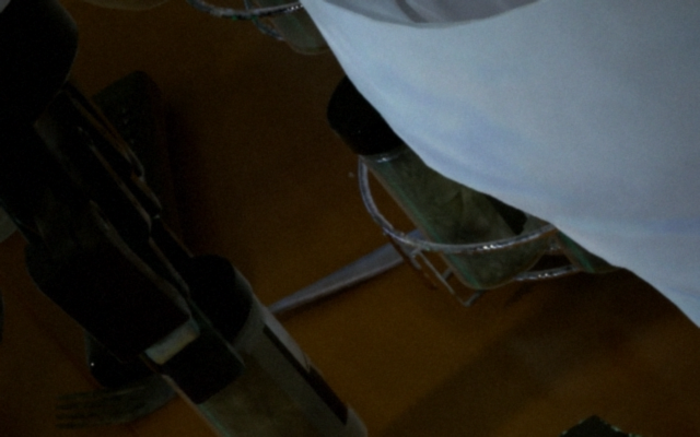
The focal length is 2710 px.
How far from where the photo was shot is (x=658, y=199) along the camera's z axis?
0.551m

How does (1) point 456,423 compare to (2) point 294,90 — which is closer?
(1) point 456,423

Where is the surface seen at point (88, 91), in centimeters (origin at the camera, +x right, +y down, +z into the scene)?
(-12.8, -6.2, 132.1)

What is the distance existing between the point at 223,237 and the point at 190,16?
18.6 centimetres

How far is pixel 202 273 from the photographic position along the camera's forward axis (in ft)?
3.076

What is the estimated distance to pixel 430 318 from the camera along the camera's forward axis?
1.040 metres

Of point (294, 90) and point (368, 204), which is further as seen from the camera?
point (294, 90)

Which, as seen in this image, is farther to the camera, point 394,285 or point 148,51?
point 148,51

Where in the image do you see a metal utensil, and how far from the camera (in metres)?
(148, 403), 1.105 metres

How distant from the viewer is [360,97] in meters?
0.972

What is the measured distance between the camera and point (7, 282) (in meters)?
1.240

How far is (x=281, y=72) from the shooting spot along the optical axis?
1229 mm

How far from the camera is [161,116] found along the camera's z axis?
4.062 feet

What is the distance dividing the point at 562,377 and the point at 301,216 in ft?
0.661

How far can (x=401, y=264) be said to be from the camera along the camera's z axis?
1.075 metres

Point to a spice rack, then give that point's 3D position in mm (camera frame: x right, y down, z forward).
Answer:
(395, 237), at (17, 7, 1006)

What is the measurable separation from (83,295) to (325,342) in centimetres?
23.6

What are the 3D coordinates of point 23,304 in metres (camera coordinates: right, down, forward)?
(-0.147, 0.039, 1.219)

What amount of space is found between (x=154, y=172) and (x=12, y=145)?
338mm
